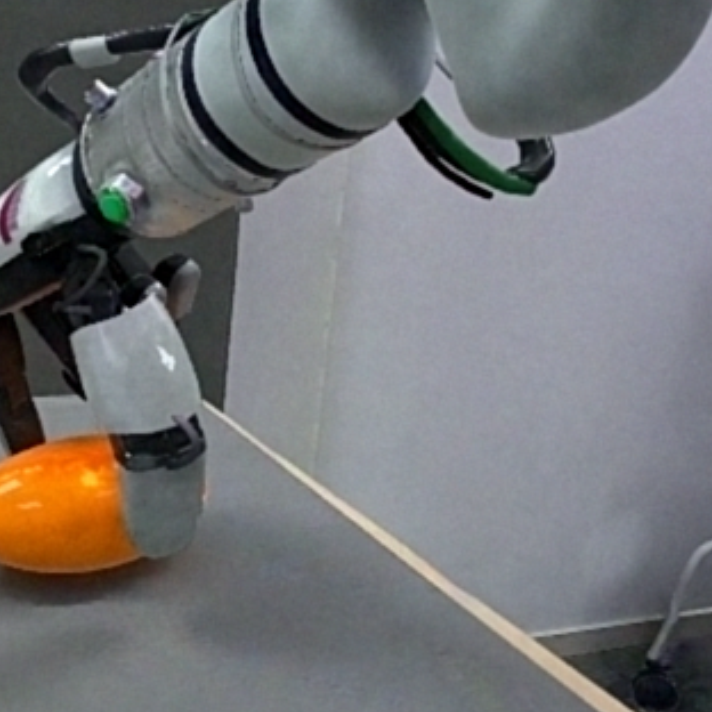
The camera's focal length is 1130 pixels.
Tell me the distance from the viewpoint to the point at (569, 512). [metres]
Roughly 2.1 metres.
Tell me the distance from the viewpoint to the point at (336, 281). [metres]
Roughly 1.7 metres.
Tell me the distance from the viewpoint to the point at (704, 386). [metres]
Roughly 2.1 metres.
